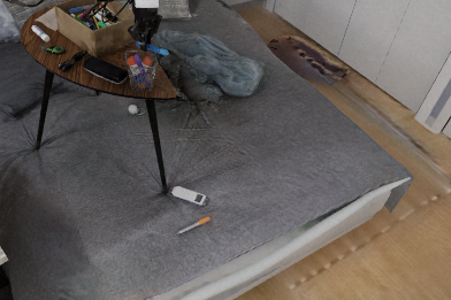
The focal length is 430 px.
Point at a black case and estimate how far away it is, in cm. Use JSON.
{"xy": [97, 68], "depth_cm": 144.5}
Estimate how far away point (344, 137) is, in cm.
205.9
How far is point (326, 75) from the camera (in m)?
3.06
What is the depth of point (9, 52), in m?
2.21
